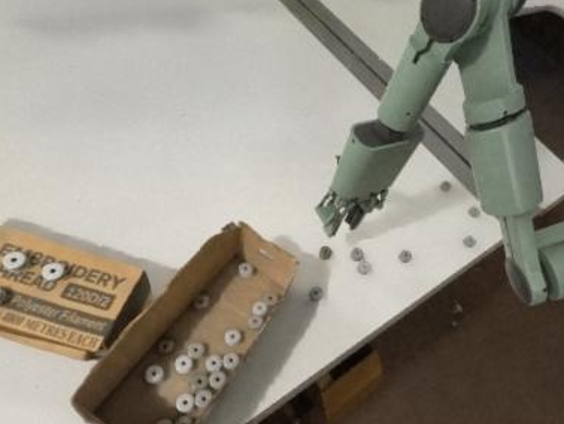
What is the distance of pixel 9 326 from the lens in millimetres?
413

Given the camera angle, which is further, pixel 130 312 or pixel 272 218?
pixel 272 218

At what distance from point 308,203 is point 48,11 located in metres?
0.741

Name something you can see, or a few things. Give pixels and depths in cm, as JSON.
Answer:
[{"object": "open brown cardboard box", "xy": [99, 403], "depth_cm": 45.0}]

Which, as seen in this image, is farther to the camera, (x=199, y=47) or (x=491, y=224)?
(x=199, y=47)

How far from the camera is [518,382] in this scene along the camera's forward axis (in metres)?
1.398

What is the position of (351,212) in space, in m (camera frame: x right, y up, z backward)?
(0.116, -0.003, -0.576)

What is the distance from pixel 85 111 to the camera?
757 millimetres

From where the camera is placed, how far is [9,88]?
29.98 inches

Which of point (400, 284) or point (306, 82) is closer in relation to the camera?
point (400, 284)

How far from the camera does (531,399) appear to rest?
1362 mm

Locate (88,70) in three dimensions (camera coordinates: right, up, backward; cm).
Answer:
(-38.5, 28.2, -82.6)

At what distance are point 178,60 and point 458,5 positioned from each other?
0.722 metres

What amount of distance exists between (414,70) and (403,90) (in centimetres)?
2.1

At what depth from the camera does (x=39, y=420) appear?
442 mm

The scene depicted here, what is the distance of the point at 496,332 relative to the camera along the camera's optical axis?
5.022 ft

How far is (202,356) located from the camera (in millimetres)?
500

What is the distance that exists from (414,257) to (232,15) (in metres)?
0.811
